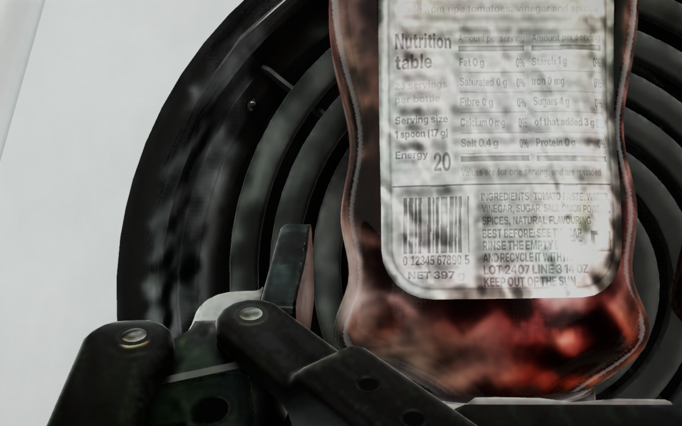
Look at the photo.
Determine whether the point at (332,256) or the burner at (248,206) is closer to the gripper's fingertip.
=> The point at (332,256) is the nearer one.
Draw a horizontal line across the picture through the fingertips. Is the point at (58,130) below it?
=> No.
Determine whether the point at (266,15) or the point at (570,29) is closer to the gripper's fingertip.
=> The point at (570,29) is the nearer one.
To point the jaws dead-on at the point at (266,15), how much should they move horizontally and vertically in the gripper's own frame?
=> Go 2.4 inches left and 1.8 inches up.
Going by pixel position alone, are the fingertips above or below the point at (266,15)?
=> The fingertips appear below the point at (266,15) in the shot.
